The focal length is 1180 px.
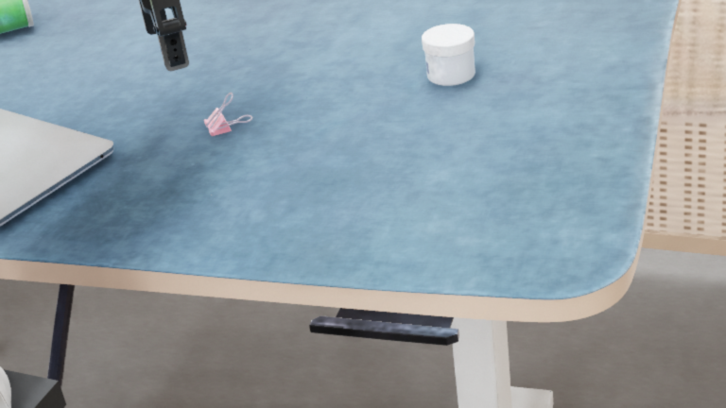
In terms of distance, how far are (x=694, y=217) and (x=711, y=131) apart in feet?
0.561

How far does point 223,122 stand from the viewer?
119.4 centimetres

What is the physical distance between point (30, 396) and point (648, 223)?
1419 mm

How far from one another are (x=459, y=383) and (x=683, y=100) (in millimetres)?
734

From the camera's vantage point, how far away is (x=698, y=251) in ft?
6.670

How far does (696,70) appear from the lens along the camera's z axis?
1862 millimetres

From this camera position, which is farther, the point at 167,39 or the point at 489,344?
the point at 489,344

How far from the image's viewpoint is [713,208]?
6.515ft

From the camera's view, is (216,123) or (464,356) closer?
(216,123)

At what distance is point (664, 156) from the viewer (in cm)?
196.4

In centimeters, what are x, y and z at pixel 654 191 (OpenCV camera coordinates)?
(49.6, -2.2, 200.6)

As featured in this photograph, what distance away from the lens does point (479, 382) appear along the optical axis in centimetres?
140.4

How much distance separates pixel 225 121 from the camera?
1.195 metres

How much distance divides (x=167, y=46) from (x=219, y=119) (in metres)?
0.125

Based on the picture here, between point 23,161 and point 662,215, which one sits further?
point 662,215

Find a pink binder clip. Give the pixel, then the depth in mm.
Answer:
(220, 127), 1183 mm

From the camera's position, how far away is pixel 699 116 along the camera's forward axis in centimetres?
190.3

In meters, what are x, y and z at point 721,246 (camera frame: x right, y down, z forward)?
(0.611, 0.072, 2.011)

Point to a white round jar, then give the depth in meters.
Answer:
(455, 75), 1.196 meters
